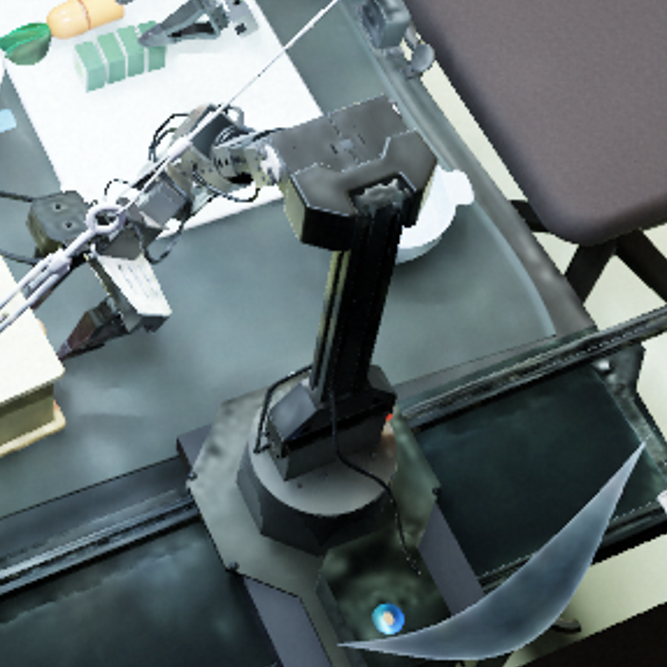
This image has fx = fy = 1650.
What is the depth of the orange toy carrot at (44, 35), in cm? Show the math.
Actual size ≈ 9.4 cm
Edge pixels: (4, 57), (85, 14)
Apparent size = √((85 − 4)² + (57 − 14)²) = 92 px
Depth = focal length × actual size ÷ apparent size = 1650 × 9.4 ÷ 92 = 168.6 cm
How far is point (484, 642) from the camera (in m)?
1.12
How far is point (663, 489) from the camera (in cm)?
149.5
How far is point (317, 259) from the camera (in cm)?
161.0
